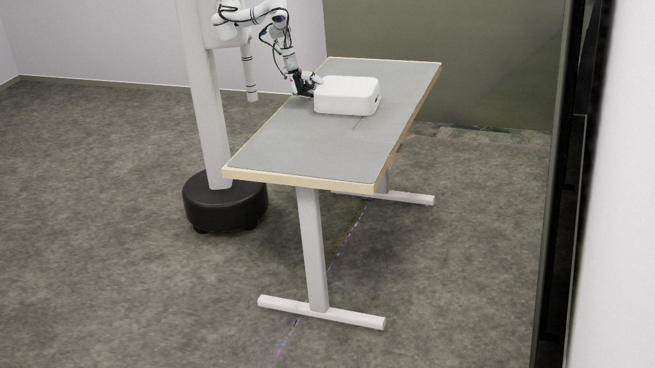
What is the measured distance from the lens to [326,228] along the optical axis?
3654 mm

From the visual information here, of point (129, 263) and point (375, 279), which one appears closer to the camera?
point (375, 279)

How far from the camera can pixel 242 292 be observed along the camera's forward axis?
3253 mm

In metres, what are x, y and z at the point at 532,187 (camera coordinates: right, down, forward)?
(1.124, 0.019, 3.841)

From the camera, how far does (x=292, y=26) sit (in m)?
4.804

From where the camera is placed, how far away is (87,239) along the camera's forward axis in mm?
3740

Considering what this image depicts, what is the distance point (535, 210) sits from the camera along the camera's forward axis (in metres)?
3.648

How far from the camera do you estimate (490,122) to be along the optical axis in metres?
4.479

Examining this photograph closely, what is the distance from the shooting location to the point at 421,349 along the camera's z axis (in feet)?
9.356

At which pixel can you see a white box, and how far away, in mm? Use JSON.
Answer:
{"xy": [352, 94], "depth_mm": 2983}

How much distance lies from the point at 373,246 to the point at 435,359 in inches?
32.14

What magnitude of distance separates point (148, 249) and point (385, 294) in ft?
4.197

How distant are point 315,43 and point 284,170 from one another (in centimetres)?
235.7

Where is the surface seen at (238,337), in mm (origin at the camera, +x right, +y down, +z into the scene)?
(-382, 656, 3000)

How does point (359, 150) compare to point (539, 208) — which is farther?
point (539, 208)

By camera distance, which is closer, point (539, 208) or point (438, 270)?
point (438, 270)

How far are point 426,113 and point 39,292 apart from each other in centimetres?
257.4

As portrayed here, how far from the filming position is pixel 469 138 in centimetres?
438.2
